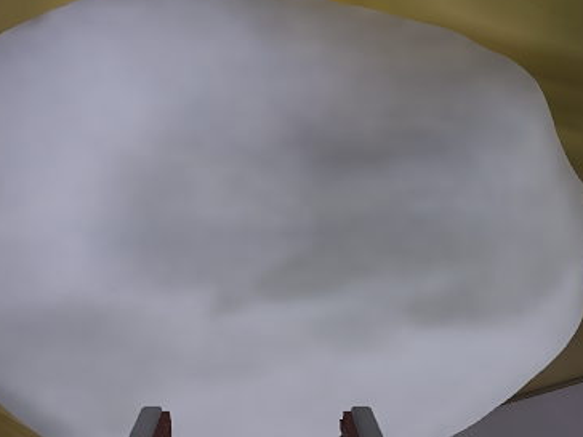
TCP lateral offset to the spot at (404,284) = 4.4 centimeters right
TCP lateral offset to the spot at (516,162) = 6.2 centimeters right
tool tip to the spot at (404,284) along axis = 2.3 centimeters
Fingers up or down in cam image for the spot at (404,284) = up
